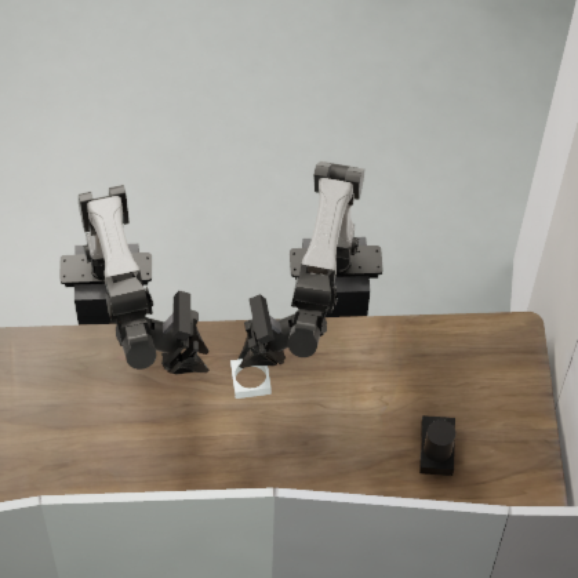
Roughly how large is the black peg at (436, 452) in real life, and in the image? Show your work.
Actual size ~ 12.1 cm
Opposite edges: (436, 474), (438, 416)
Size in pixels = sqrt((438 - 436)**2 + (474 - 416)**2) = 58 px
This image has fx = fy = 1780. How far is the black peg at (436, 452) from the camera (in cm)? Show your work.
Distance = focal length * actual size / size in pixels = 1780 * 12.1 / 58 = 371.3 cm
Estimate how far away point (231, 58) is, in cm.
498.8
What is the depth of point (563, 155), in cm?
366.9
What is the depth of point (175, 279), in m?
4.637
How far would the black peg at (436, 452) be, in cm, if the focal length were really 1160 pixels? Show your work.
Distance = focal length * actual size / size in pixels = 1160 * 12.1 / 58 = 242.0 cm
